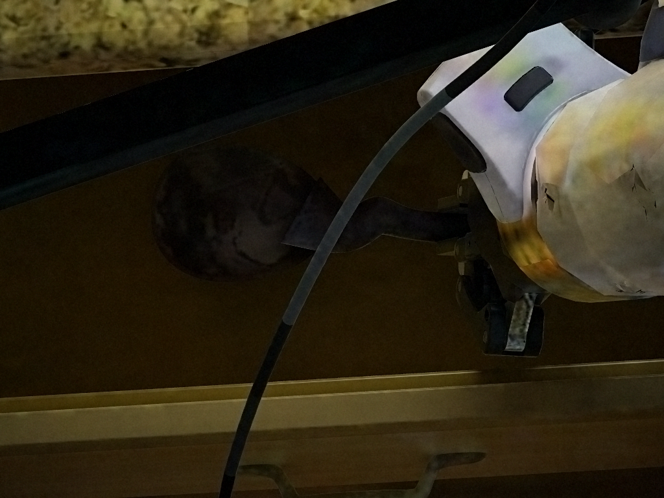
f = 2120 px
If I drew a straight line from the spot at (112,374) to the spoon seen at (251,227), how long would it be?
around 118 millimetres
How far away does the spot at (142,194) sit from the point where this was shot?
around 1153 millimetres
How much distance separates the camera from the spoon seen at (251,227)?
around 1081 millimetres
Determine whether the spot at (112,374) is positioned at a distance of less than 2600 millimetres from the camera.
yes
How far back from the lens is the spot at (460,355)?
around 1119 millimetres
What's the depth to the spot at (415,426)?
around 980 millimetres
